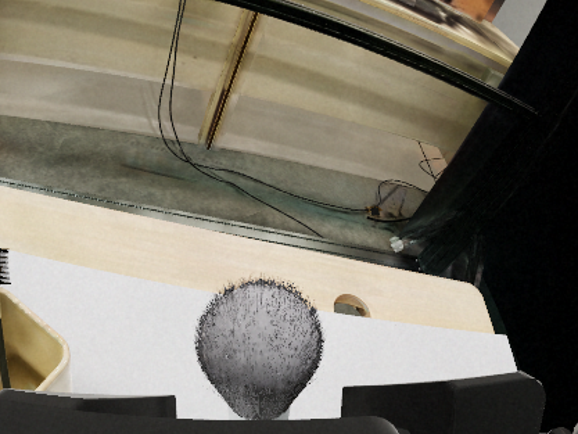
the black makeup brush @ [257, 366] observed depth:
10.1cm
more remote of the surface at [86, 131] and the surface at [293, 334]:
the surface at [86, 131]
extra camera distance the surface at [394, 246] compared to the surface at [345, 372]:
118.9cm
more remote of the surface at [336, 365] and the surface at [537, 297]:
the surface at [537, 297]
distance camera to the surface at [366, 226]:
174.3cm
